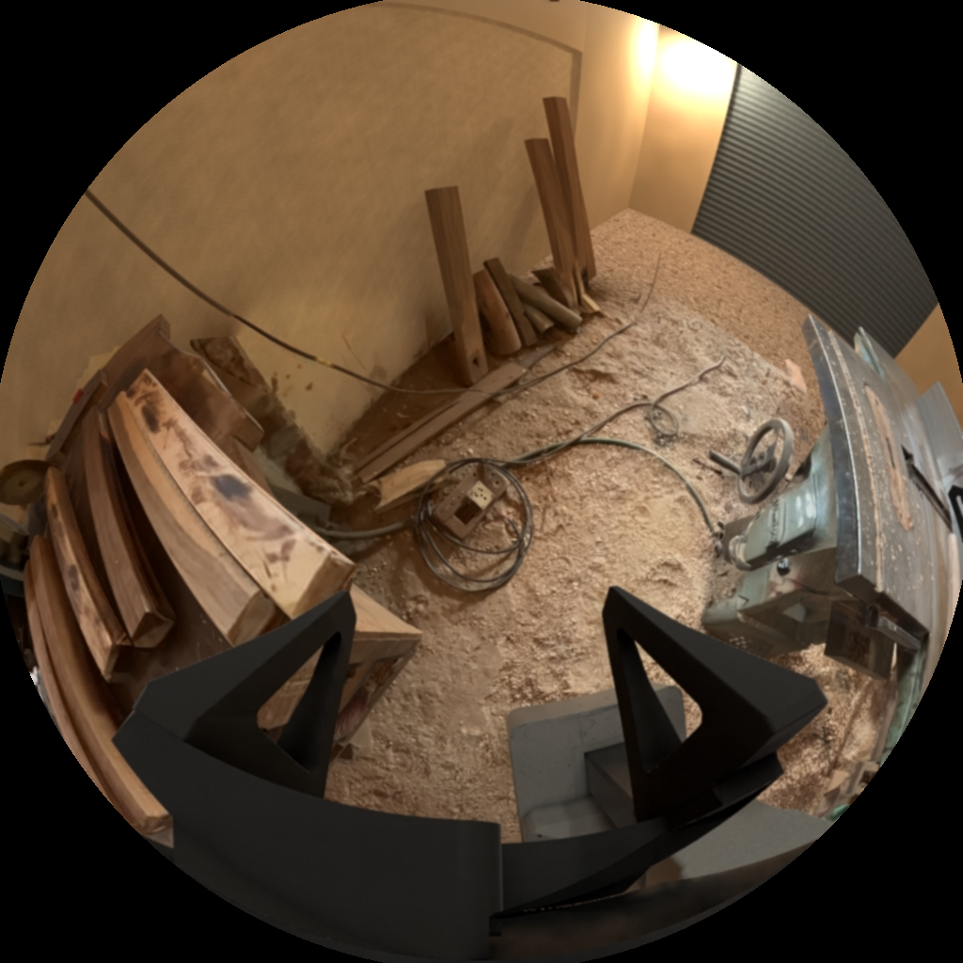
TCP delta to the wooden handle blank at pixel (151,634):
Left by 28.8 cm, down by 11.0 cm and forward by 2.1 cm
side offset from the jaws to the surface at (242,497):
Left by 17.0 cm
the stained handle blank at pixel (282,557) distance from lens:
18.2 cm
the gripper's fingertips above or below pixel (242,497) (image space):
Below
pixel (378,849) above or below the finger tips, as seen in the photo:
Below
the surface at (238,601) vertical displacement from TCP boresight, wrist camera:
Down by 5.7 cm
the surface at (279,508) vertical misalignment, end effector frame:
Down by 1.4 cm
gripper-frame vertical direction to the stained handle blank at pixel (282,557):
Down
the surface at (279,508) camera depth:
19.8 cm
